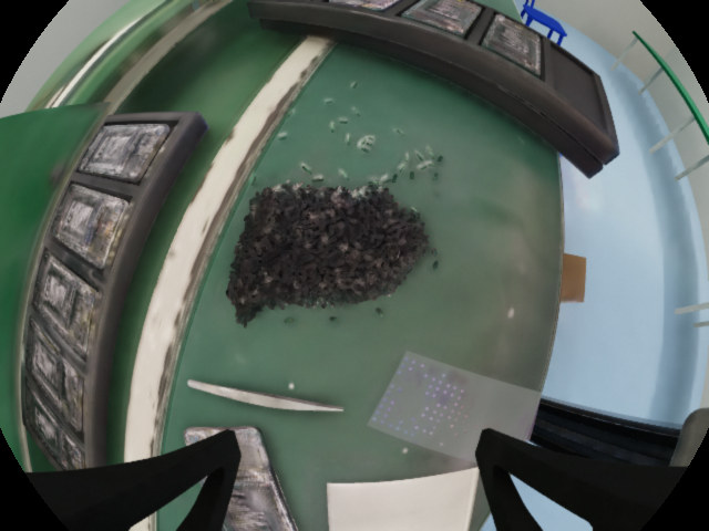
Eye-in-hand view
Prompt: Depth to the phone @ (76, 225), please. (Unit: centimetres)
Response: 19.1 centimetres

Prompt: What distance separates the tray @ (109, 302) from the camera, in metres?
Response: 0.180 metres

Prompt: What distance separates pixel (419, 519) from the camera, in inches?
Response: 6.0 inches

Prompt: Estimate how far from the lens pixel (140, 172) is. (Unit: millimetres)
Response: 205 millimetres

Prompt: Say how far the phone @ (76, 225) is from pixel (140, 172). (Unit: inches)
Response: 4.5 inches

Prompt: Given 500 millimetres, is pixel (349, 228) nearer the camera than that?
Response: yes

